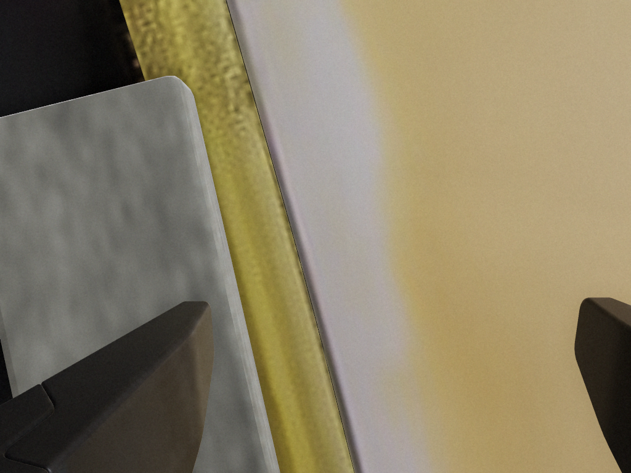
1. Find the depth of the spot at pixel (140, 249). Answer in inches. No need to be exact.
6 in
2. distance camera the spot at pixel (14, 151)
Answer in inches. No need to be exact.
6 in
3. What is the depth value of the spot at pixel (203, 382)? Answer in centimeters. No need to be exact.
10 cm
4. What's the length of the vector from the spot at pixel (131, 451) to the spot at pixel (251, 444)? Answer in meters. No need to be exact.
0.07 m
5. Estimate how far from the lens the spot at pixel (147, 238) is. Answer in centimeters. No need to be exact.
15 cm
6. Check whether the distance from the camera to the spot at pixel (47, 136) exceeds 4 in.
yep
